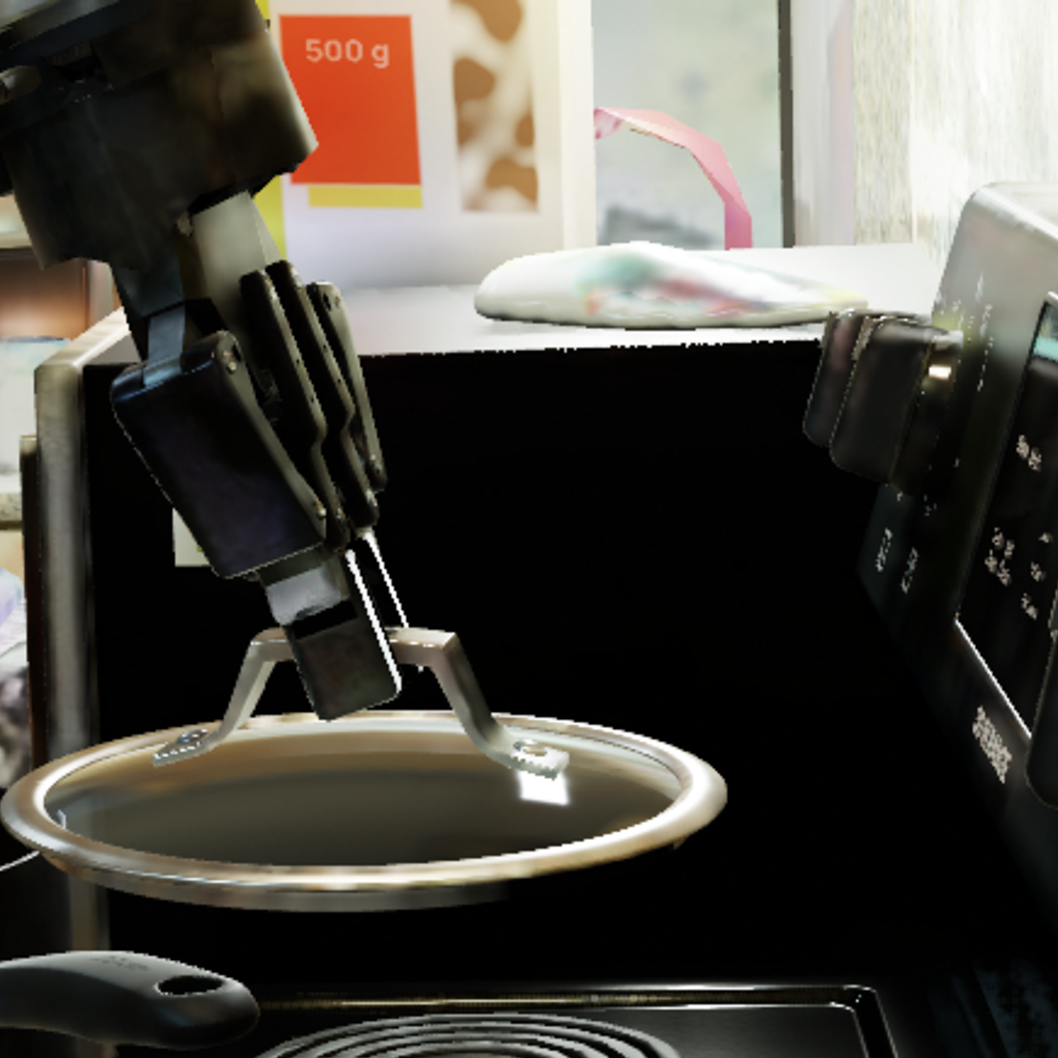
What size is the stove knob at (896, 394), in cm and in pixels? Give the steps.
Actual size ≈ 5.2 cm
Opposite edges: (874, 481), (916, 321)
Apparent size = √((916 − 874)² + (481 − 321)²) = 165 px
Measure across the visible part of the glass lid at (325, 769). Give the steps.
Actual size ≈ 16.9 cm
Opposite edges: (37, 769), (714, 769)
Apparent size = 714 − 37 = 677 px
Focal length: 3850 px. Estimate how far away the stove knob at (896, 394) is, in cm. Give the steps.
Distance from the camera = focal length × actual size / apparent size = 3850 × 5.2 / 165 = 121.3 cm
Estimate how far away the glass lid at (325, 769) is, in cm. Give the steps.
Distance from the camera = focal length × actual size / apparent size = 3850 × 16.9 / 677 = 96.1 cm
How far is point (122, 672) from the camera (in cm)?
145.8
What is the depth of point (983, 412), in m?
1.172
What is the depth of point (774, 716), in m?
1.445
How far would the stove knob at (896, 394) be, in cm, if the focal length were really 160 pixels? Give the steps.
Distance from the camera = focal length × actual size / apparent size = 160 × 5.2 / 165 = 5.0 cm
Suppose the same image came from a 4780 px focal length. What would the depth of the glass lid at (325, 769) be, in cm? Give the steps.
Distance from the camera = focal length × actual size / apparent size = 4780 × 16.9 / 677 = 119.3 cm
